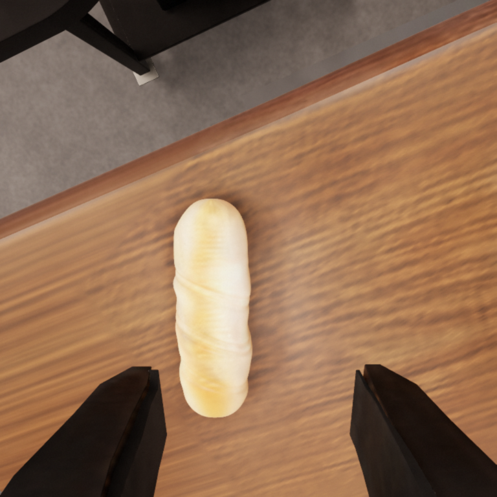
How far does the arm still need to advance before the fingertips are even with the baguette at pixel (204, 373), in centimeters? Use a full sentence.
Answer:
In the pointing direction, the distance still to close between the jaws and the baguette at pixel (204, 373) is 4.2 cm.
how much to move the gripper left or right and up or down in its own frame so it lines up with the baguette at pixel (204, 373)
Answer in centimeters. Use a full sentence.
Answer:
Aligning the claw with the baguette at pixel (204, 373) in the tool frame takes 2.1 cm to the left and 2.7 cm down.
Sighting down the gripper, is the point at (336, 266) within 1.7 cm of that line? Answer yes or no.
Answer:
no
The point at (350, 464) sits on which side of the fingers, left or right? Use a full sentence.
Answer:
To reach the point at (350, 464), the hand has to go right.
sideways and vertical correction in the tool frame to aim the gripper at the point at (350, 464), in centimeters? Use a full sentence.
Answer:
To center the point at (350, 464) on the tool axis, the gripper moves 5.6 cm to the right and 11.2 cm down.
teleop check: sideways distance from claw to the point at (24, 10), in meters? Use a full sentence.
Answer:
The sideways correction needed to align the end effector with the point at (24, 10) is 0.105 m to the left.
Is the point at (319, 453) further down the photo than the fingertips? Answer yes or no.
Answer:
Yes.
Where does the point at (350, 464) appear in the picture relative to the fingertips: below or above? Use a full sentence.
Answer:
In the picture, the point at (350, 464) is below the fingertips.
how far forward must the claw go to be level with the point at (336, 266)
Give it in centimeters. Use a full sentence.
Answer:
In the gripper's forward direction, the gap from the tips to the point at (336, 266) measures 7.0 cm.
